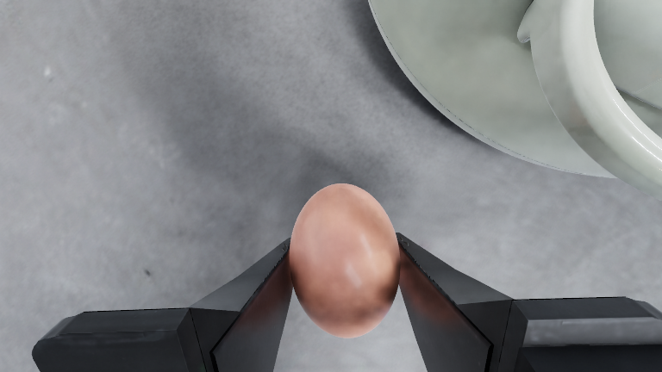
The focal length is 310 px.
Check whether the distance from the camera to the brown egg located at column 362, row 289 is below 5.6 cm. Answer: no
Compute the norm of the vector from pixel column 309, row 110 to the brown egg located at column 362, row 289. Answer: around 11.5 cm
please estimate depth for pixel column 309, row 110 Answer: around 18.1 cm
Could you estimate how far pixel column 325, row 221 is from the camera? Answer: around 10.3 cm
